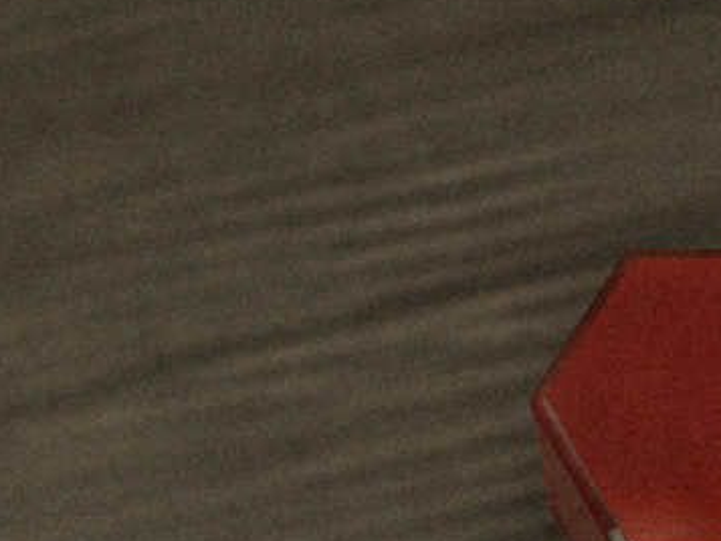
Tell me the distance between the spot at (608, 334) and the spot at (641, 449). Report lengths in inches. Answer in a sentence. It's about 0.6 inches.
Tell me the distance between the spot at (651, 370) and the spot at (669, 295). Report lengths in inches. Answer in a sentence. It's about 0.4 inches.
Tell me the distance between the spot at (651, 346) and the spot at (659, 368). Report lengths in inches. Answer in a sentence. It's about 0.1 inches.
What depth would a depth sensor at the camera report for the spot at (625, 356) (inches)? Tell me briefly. Close to 9.6 inches.
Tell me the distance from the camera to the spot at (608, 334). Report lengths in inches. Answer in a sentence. It's roughly 9.7 inches from the lens.
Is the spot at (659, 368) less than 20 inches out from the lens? Yes
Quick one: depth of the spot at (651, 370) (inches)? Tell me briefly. Looks like 9.6 inches.
